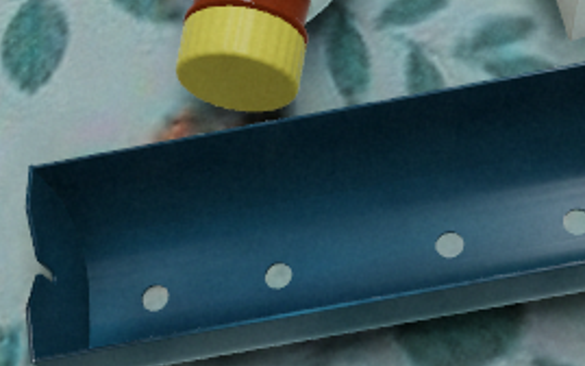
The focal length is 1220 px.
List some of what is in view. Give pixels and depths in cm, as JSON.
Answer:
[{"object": "dark teal case", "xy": [214, 245], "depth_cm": 36.6}]

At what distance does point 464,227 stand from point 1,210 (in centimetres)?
14.6

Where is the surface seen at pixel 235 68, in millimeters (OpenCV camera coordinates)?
(-16, -32, 348)

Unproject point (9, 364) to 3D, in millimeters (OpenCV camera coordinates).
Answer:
(-83, 53, 367)

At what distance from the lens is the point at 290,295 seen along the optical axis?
356mm

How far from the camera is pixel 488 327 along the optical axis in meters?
0.34

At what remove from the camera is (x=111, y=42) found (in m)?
0.41

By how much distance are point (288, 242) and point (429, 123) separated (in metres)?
0.06

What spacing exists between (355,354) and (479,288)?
2.14 inches

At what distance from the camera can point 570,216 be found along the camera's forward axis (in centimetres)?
34.9

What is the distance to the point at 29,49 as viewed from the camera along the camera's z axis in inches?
16.32

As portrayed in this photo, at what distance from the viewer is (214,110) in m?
0.39

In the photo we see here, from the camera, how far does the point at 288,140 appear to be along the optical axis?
0.34 meters

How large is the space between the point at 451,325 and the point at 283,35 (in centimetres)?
9.5

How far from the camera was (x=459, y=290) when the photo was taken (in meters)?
0.30
